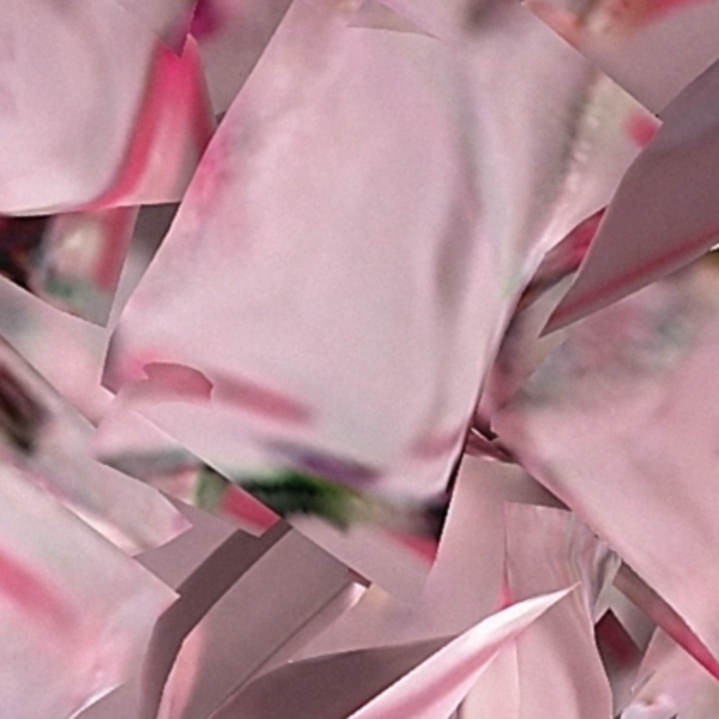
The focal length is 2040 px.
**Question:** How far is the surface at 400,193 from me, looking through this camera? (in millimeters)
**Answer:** 204 mm

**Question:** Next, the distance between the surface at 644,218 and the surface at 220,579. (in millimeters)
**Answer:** 60 mm

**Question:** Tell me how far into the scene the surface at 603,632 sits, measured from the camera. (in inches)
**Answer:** 10 in

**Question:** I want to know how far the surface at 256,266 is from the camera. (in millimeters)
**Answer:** 205 mm

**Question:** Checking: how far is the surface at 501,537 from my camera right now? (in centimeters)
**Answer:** 25 cm

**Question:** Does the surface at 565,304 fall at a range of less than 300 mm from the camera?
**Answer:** Yes

